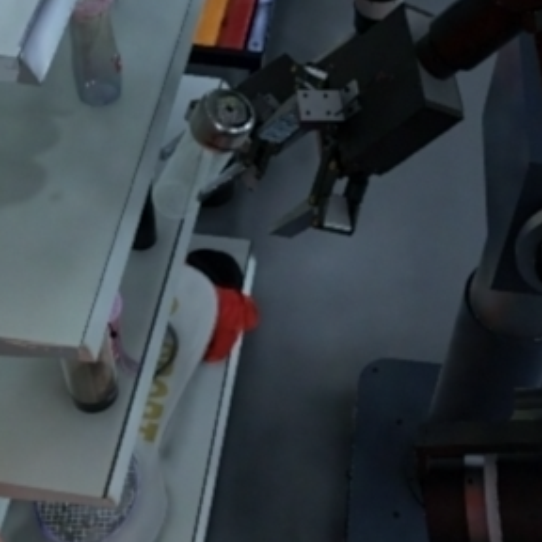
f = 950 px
What's the depth of the spot at pixel (514, 239) in this frame in feet? Answer: roughly 3.5ft
The spot at pixel (382, 309) — depth in feet? Answer: roughly 8.0ft
how far the spot at pixel (422, 401) from the spot at pixel (437, 217)
Report lengths in feet. Answer: roughly 2.5ft
Can you tell me whether the spot at pixel (437, 217) or the spot at pixel (422, 401) is closer to the camera? Answer: the spot at pixel (422, 401)
Estimate depth: the spot at pixel (292, 155). Report lengths in feet. Answer: roughly 9.0ft
